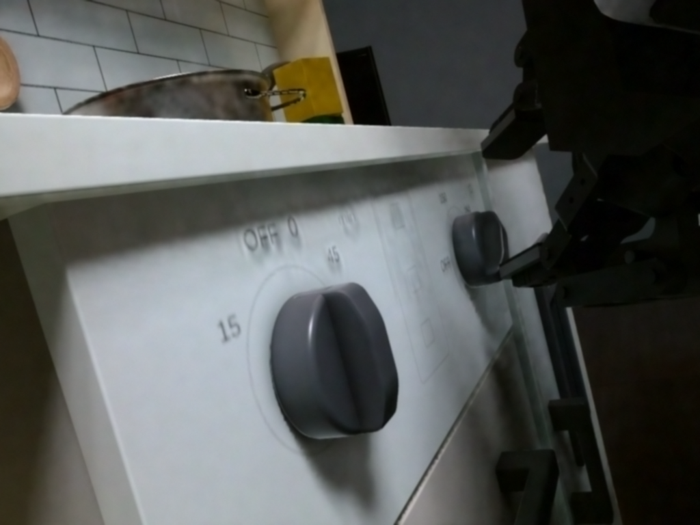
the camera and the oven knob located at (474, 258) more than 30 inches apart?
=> no
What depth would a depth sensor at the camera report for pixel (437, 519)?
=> 8.8 inches
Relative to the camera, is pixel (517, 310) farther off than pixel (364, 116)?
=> no
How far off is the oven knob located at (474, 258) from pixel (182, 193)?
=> 7.7 inches
